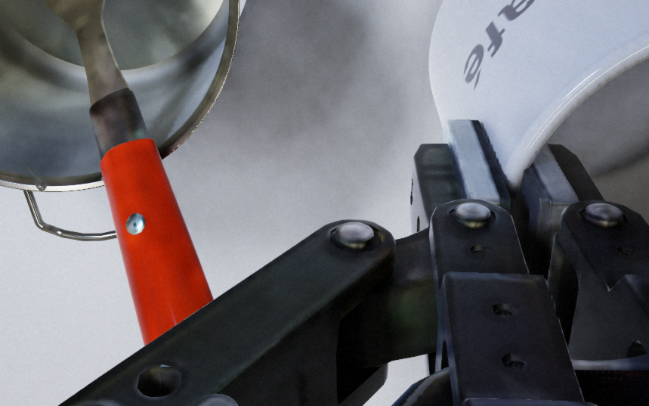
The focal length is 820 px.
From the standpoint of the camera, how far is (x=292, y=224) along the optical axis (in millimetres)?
279

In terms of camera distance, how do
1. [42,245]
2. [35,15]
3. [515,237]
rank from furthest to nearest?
1. [42,245]
2. [35,15]
3. [515,237]

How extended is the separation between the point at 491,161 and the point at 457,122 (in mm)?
17

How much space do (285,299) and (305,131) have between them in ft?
0.530

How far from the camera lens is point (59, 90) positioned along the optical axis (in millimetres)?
246

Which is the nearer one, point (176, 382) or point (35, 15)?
point (176, 382)

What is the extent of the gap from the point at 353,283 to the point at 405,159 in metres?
0.162

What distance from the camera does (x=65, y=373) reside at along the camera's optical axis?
0.309 meters

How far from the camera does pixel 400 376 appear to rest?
1.011 feet

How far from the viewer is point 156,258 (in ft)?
0.567

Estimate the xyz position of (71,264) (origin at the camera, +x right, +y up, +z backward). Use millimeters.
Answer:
(-89, -22, -287)

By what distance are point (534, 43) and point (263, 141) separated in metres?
0.126

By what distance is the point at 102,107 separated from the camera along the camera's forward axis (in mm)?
189

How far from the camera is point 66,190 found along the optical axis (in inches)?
7.75

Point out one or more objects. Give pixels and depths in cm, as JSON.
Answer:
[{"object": "red-handled utensil", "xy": [147, 264], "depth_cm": 17.3}]

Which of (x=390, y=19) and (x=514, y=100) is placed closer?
(x=514, y=100)

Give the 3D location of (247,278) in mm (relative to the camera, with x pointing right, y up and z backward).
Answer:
(-10, -10, -109)

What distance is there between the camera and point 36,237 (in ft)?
0.924
